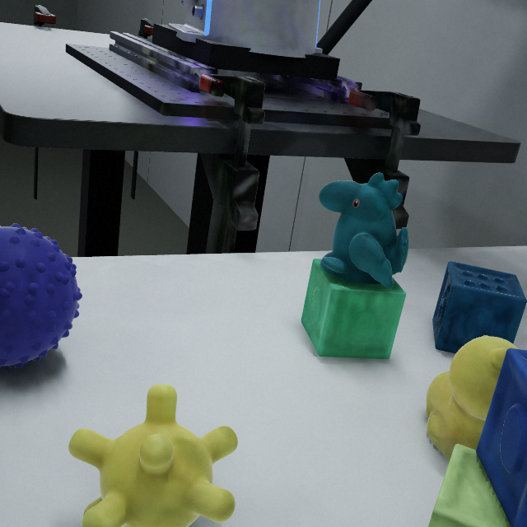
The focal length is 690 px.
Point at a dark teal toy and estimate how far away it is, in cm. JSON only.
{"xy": [369, 214], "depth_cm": 46.4}
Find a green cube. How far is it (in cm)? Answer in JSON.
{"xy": [328, 301], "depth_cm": 47.5}
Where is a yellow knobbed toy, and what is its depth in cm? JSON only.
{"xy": [165, 455], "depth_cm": 26.7}
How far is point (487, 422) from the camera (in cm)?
30.1
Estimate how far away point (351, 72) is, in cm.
180.1
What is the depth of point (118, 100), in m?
0.71
